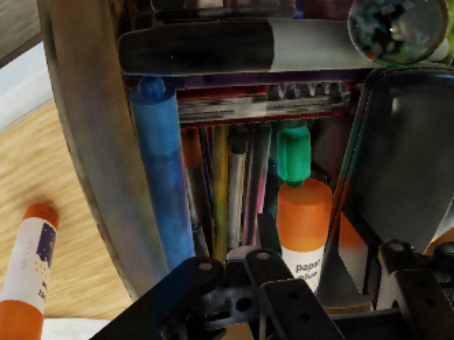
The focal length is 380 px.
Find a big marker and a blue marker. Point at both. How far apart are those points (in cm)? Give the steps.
Big marker: at (197, 48), depth: about 11.5 cm
Blue marker: at (160, 171), depth: about 13.8 cm
Offset across the image: about 4.3 cm
Depth offset = 13.8 - 11.5 = 2.3 cm
Straight-line distance = sqrt(offset across the image^2 + depth offset^2) = sqrt(4.3^2 + 2.3^2) = 4.9 cm
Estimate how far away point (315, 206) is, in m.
0.17
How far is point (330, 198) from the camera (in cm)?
17.4
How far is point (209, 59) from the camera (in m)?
0.12
